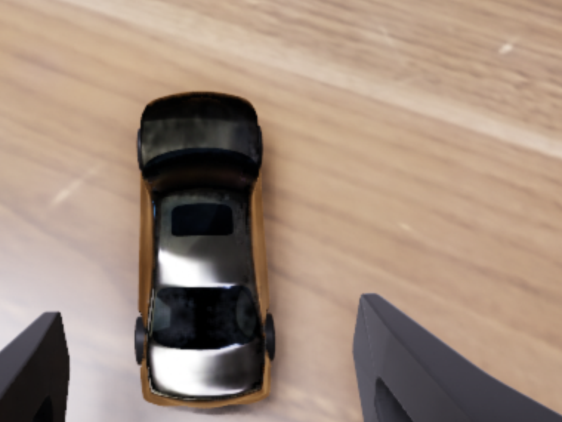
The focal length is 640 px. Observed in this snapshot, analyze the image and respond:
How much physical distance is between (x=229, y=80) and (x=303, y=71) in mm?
20

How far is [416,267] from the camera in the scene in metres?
0.15

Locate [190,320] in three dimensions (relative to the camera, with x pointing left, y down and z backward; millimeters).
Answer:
(18, 22, -125)

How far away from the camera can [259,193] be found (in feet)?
0.49

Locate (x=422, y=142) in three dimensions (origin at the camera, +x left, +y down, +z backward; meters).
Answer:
(-0.035, -0.017, -0.168)

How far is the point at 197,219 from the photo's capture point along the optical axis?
13.0cm

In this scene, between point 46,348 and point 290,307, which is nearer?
point 46,348

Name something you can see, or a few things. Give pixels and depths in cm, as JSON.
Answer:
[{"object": "black toy car", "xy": [216, 234], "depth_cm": 12.9}]

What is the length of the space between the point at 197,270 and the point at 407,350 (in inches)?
1.99

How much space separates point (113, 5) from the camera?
174 mm

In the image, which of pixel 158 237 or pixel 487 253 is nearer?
pixel 158 237

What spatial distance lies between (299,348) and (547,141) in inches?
3.31

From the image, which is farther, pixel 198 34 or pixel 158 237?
pixel 198 34

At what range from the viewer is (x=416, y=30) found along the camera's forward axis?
0.594 feet

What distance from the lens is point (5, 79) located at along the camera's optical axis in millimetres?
162

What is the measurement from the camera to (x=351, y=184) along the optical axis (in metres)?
0.16

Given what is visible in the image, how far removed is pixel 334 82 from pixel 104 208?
6.9 cm

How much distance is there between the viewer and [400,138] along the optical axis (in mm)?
168
